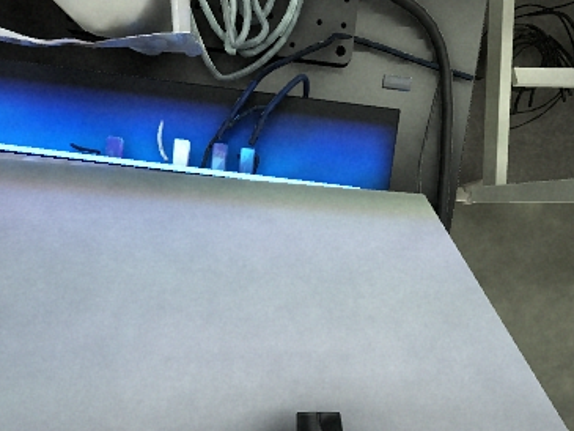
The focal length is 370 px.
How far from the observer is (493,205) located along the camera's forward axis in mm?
1219

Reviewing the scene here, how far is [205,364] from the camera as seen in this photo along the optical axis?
13.6 cm

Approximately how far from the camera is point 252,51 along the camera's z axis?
0.386m

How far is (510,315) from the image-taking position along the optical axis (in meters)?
1.229

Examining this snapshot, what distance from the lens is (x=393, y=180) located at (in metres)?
0.415

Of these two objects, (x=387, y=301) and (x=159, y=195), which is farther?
(x=159, y=195)

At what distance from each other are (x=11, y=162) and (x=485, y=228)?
128.1 centimetres

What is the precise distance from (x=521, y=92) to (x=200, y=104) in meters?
1.226

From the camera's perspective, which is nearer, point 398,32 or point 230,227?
point 230,227

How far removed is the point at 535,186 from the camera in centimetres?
82.3

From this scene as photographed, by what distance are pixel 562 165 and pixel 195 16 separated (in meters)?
1.290

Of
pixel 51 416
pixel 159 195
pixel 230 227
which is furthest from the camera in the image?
pixel 159 195

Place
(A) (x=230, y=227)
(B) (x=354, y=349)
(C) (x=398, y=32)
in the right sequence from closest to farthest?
(B) (x=354, y=349)
(A) (x=230, y=227)
(C) (x=398, y=32)

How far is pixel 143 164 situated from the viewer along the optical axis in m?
0.293

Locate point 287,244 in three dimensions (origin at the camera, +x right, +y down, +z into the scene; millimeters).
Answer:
(0, 17, 212)

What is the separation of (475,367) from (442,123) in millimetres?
321

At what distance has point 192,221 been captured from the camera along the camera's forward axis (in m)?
0.229

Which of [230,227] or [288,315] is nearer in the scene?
[288,315]

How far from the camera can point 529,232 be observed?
121.9 cm

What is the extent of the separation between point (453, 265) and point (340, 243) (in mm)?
65

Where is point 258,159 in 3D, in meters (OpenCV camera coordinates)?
(-0.023, -0.046, 0.315)

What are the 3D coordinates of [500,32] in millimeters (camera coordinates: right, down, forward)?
(573, -486, 1012)

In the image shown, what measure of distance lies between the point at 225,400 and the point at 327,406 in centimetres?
3.5
